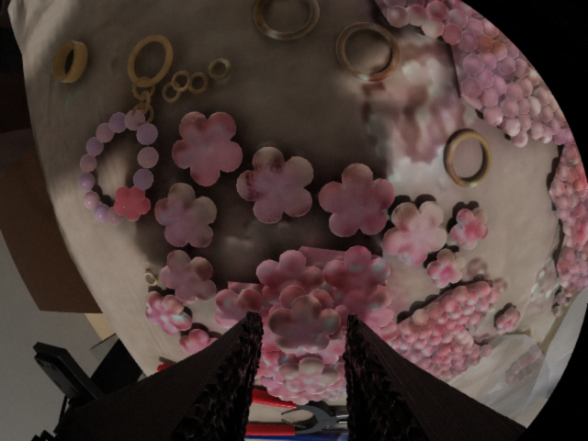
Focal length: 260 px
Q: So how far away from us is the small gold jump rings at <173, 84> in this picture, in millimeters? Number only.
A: 82
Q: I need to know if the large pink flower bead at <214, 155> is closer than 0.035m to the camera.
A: No
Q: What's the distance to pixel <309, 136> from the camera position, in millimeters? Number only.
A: 91
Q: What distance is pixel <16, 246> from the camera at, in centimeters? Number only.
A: 35
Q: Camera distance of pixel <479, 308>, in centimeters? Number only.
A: 10
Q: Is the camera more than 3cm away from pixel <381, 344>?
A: Yes
